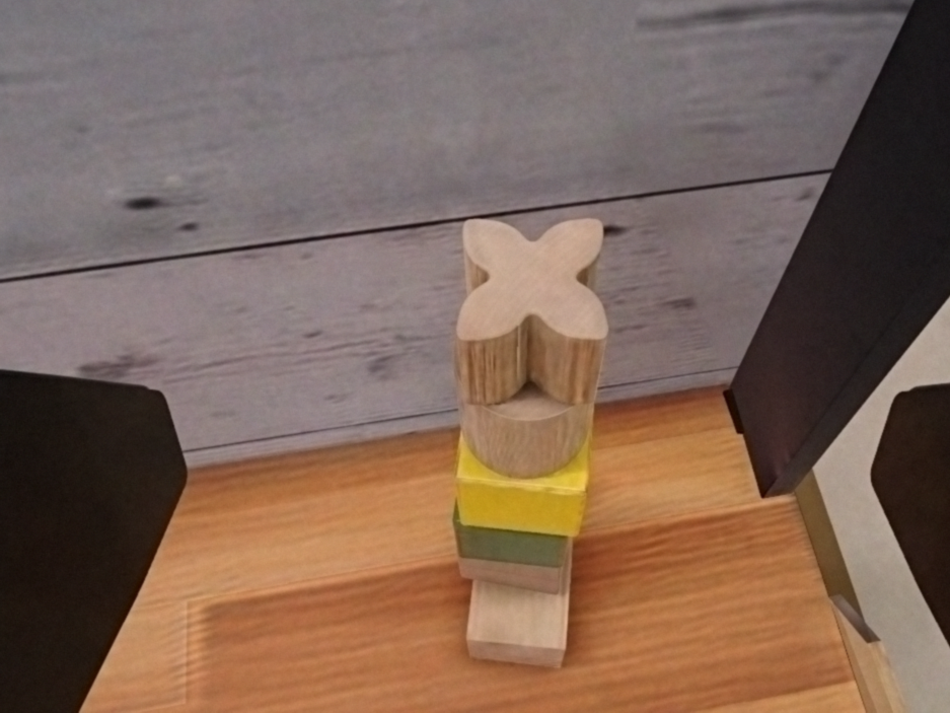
**Question:** How far is the point at (293, 568) displaced sideways from the gripper fingers (inches)? Just the number. Count left as positive.
**Answer:** 3.0

**Question:** Distance from the jaw tips to the cylinder along the approach axis (inches)? Just the number.
**Answer:** 2.3

**Question:** What's the distance from the claw tips to the point at (799, 645) (inches)? Just the number.
**Answer:** 9.2

**Question:** Need the left-right offset of the point at (539, 698) wrt the fingertips. (in inches) Just the number. Positive means left.
**Answer:** -0.2

**Question:** Could you tell me how far to the left or right the yellow cube at (489, 494) is from the fingers (inches)? Just the number. Count left as positive.
**Answer:** 0.3

**Question:** In gripper-forward terms, how far away is the wooden block at (527, 629) from the tips (inches)? Just the number.
**Answer:** 3.6

**Question:** How far ahead of your fingertips is the wooden cross-shaped block at (513, 276), counting only the way the gripper faces (inches)? Just the number.
**Answer:** 2.3

